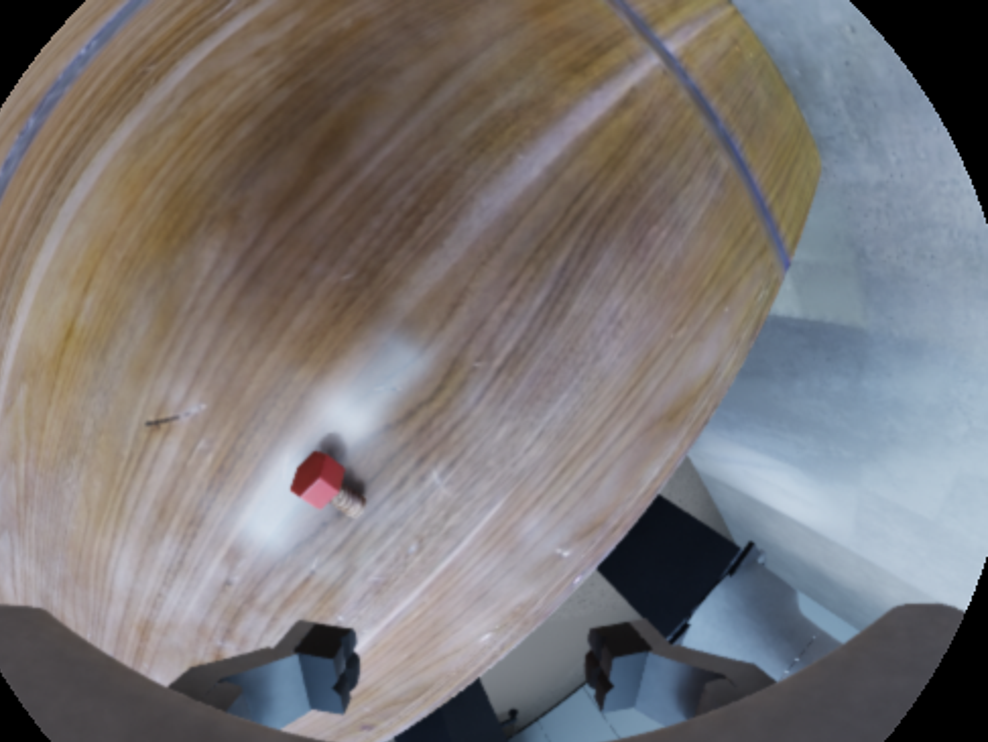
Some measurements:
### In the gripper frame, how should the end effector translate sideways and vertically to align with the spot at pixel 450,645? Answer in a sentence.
The sideways and vertical offset from the gripper's axis to the spot at pixel 450,645 is 1.3 centimeters to the left and 10.0 centimeters down.

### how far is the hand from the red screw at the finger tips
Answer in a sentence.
The distance from the fingertips to the red screw is 9.9 centimeters.

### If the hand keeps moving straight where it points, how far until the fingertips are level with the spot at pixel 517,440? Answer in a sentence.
The remaining forward travel before the fingers are even with the spot at pixel 517,440 is 11.3 centimeters.

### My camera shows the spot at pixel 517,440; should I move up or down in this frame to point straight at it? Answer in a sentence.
In the gripper's camera frame, the direction toward the spot at pixel 517,440 is up.

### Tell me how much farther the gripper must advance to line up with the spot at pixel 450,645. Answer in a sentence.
The fingertips would draw even with the spot at pixel 450,645 after a forward move of 15.1 centimeters.

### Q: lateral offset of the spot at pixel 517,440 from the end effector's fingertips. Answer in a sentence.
To line the gripper up with the spot at pixel 517,440, it needs to move 2.5 centimeters to the right.

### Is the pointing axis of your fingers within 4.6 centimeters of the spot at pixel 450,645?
No.

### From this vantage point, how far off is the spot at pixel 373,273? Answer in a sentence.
The estimated depth of the spot at pixel 373,273 from the camera is 15.5 centimeters.

